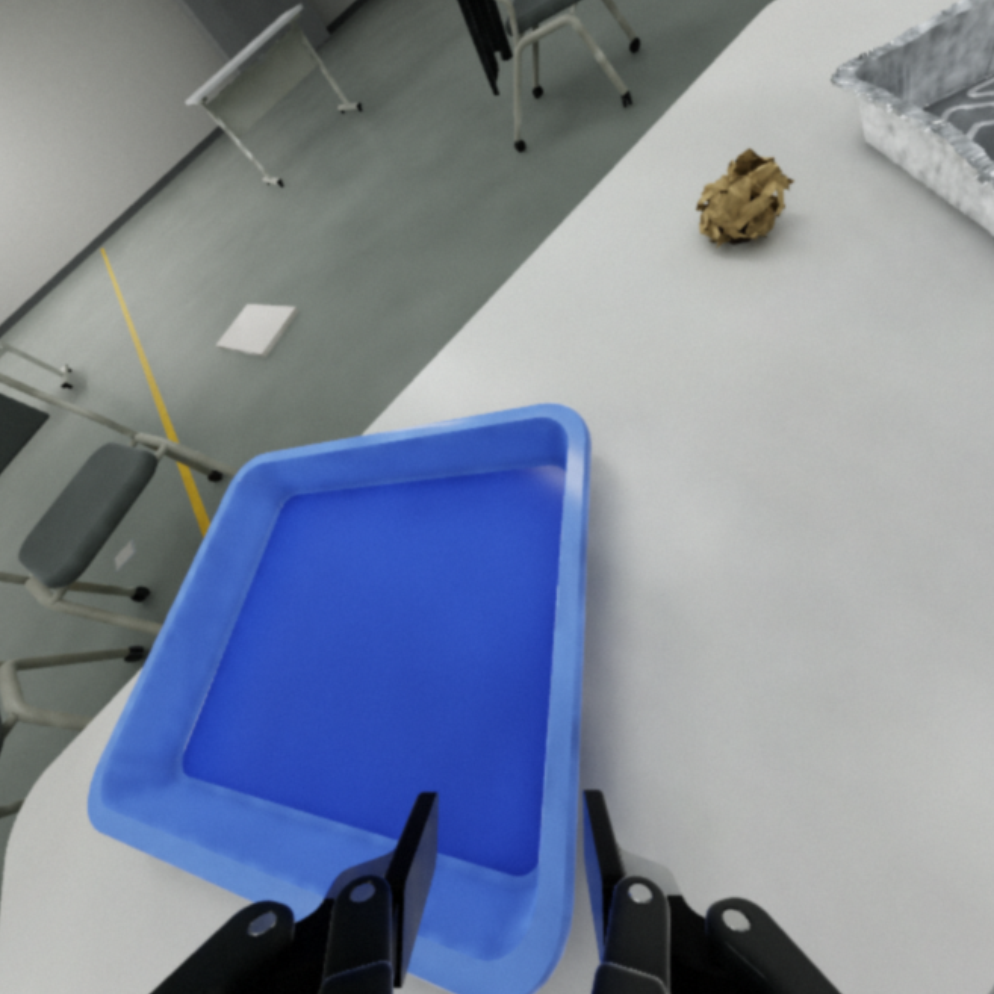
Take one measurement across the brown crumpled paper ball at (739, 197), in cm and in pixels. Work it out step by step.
True size ≈ 5.7 cm
Edges: (720, 177), (769, 230)
Apparent size = √((769 - 720)² + (230 - 177)²) = 72 px
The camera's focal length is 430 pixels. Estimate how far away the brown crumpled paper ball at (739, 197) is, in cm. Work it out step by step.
Depth = focal length · true size / apparent size = 430 · 5.7 / 72 = 34.0 cm
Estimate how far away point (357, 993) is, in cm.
7.1
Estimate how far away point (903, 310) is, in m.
0.278
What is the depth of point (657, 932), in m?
0.085
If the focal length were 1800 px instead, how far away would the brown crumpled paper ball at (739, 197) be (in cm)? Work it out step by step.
Depth = focal length · true size / apparent size = 1800 · 5.7 / 72 = 142.5 cm
